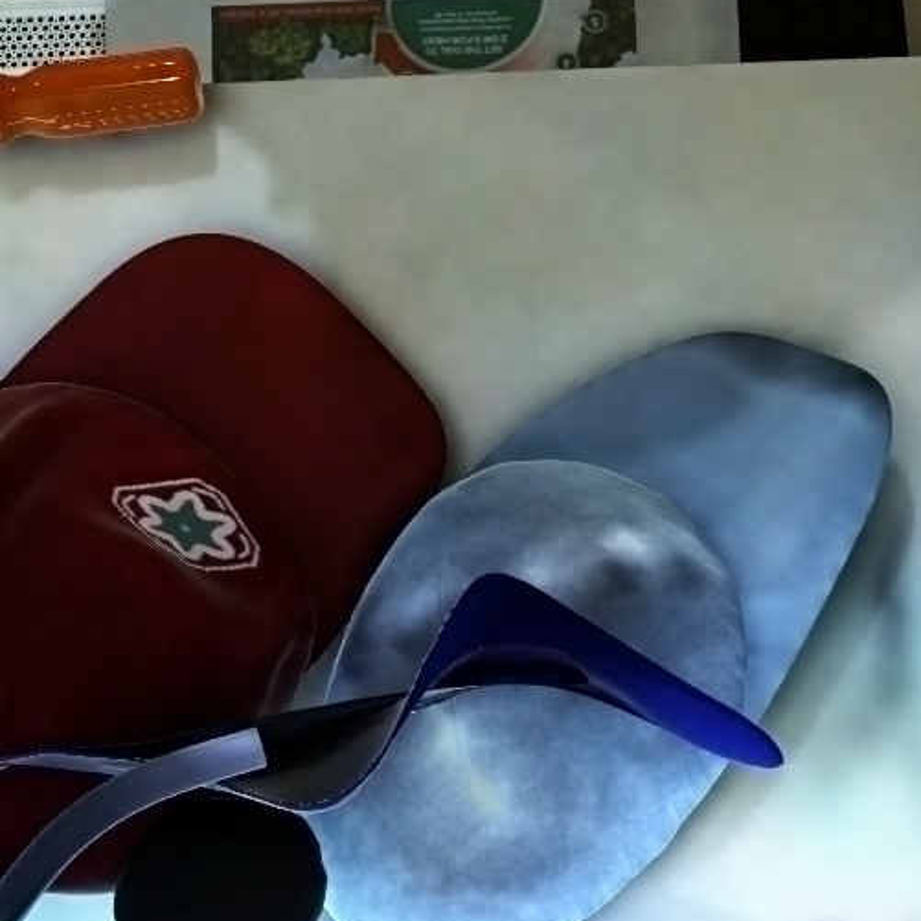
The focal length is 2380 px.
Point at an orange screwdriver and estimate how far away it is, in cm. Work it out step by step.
Pixel: (159, 94)
Opposite edges: (94, 57), (103, 132)
Size in the image = sqrt((103 - 94)^2 + (132 - 57)^2) = 76 px
Real size: about 2.9 cm
Distance from the camera = focal length * real size / size in the image = 2380 * 2.9 / 76 = 90.8 cm
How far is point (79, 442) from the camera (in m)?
0.886
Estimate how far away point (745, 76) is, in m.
0.955
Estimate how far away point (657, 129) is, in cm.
95.3
